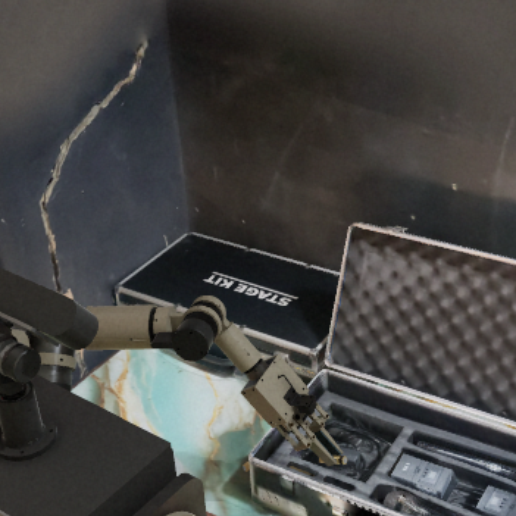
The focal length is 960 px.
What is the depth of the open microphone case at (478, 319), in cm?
171.2
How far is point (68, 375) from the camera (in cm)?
150.0
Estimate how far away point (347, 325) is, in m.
1.770
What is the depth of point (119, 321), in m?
1.473
